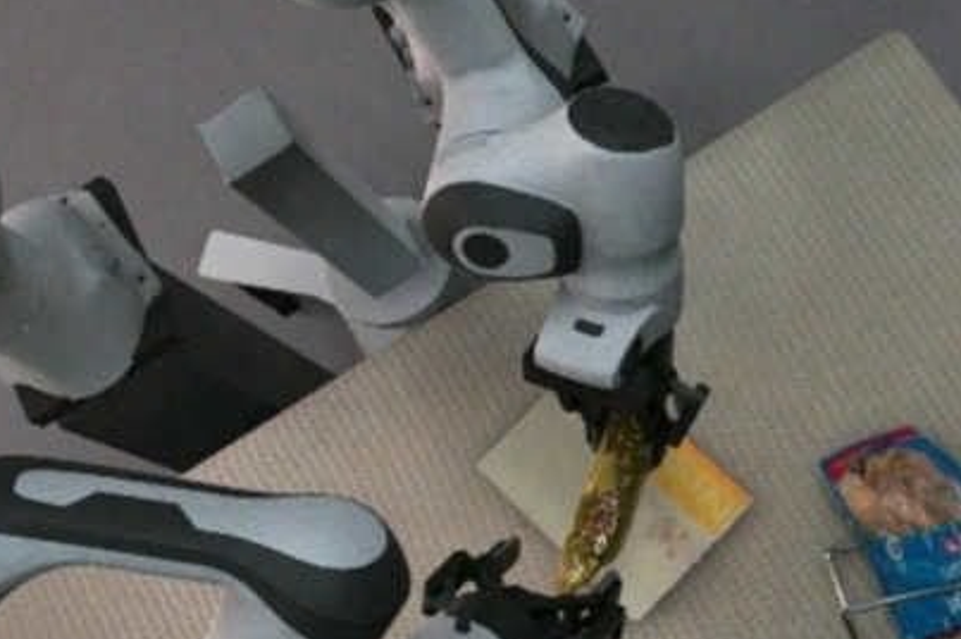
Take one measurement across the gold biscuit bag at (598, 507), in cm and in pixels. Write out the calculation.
Real span ≈ 4.7 cm
Opposite edges: (579, 500), (633, 520)
Apparent span = √((633 - 579)² + (520 - 500)²) = 58 px
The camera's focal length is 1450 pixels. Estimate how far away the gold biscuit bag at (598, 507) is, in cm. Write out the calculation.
Depth = focal length × real span / apparent span = 1450 × 4.7 / 58 = 117.5 cm
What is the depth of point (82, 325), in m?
1.376
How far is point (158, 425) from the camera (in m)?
1.565
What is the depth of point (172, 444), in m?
1.620
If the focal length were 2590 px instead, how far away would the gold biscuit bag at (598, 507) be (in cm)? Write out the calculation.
Depth = focal length × real span / apparent span = 2590 × 4.7 / 58 = 209.9 cm
